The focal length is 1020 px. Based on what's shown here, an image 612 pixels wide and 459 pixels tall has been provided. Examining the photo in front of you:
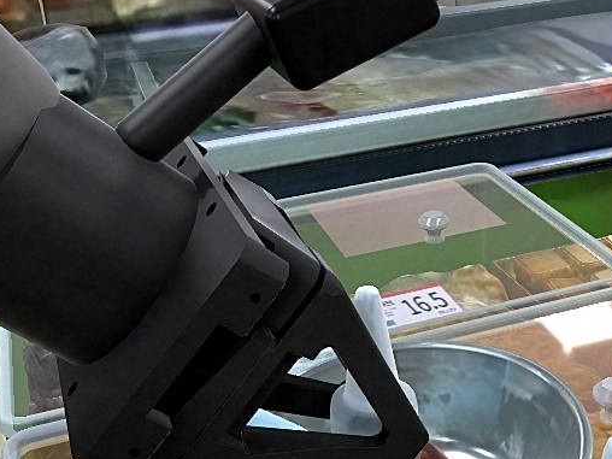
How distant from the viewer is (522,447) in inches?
22.16

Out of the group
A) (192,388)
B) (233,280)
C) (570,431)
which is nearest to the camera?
(233,280)

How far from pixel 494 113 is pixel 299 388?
5.225 ft

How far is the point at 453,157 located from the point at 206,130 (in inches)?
18.79

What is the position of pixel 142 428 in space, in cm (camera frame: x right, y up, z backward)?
(-3.7, -4.5, -23.3)

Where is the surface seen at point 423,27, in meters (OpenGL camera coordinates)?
(0.029, 0.050, -0.251)

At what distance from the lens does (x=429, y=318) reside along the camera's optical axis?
76.9cm

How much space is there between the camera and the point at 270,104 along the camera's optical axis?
213.1cm

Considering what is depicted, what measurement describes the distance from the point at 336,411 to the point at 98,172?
10.9cm

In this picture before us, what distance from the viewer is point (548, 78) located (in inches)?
83.60

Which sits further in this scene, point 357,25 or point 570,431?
point 570,431

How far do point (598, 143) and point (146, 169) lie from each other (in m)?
1.764

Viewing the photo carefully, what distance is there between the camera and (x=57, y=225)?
235 millimetres

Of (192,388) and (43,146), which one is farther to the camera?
(192,388)

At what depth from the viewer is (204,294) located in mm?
229

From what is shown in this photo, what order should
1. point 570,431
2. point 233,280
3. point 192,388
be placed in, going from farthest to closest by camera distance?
point 570,431, point 192,388, point 233,280

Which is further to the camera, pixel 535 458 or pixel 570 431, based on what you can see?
pixel 535 458

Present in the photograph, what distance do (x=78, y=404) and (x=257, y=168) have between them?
1536 mm

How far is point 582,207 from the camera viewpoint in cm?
197.0

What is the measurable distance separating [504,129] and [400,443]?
5.333 feet

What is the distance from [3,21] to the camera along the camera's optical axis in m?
2.124

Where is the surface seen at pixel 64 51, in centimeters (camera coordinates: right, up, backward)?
(-44.6, 33.0, -192.6)

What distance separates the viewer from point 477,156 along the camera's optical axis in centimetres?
185.6
